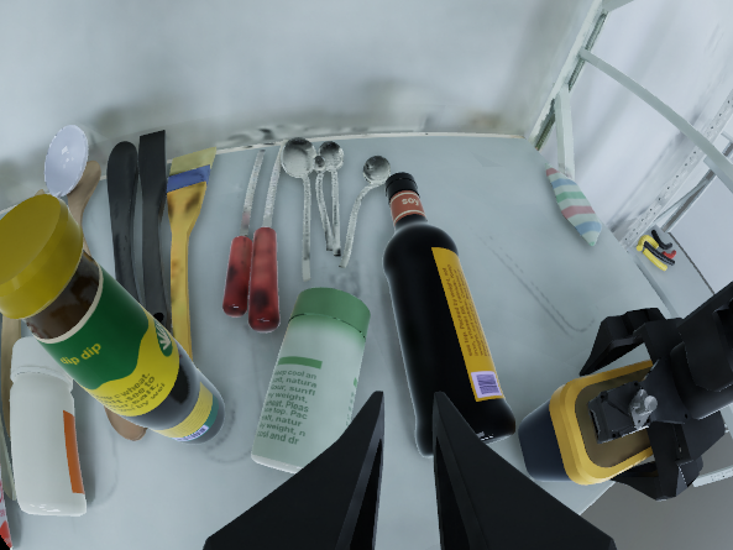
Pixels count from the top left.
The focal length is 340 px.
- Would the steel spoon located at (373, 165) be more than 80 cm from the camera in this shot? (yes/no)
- no
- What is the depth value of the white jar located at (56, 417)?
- 14.2 cm
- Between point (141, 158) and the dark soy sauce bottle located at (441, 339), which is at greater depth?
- point (141, 158)
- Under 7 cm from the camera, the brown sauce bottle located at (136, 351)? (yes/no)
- no
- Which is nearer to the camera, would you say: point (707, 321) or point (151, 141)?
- point (707, 321)
